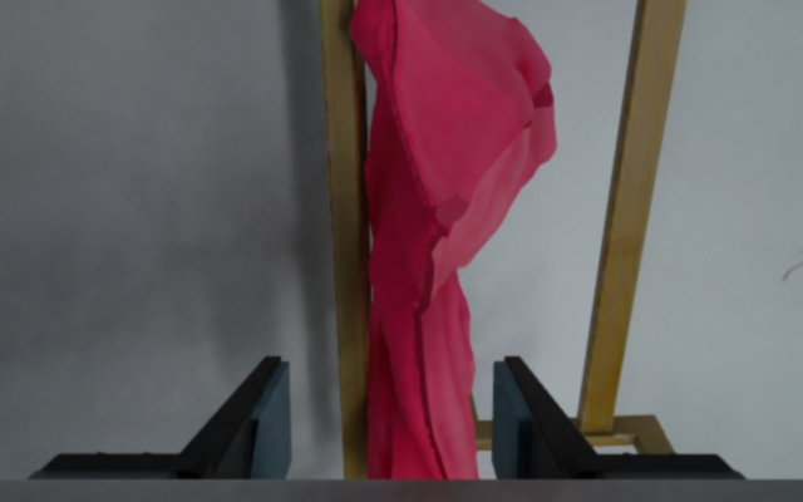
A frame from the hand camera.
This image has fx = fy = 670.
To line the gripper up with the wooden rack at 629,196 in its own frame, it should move 12.1 cm to the right and 4.5 cm up.
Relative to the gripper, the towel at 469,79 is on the right.
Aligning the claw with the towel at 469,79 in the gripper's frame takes 2.2 cm to the right and 8.9 cm up.
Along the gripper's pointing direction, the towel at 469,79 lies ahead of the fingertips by 2.5 cm.
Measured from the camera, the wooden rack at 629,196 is 34.6 cm away.
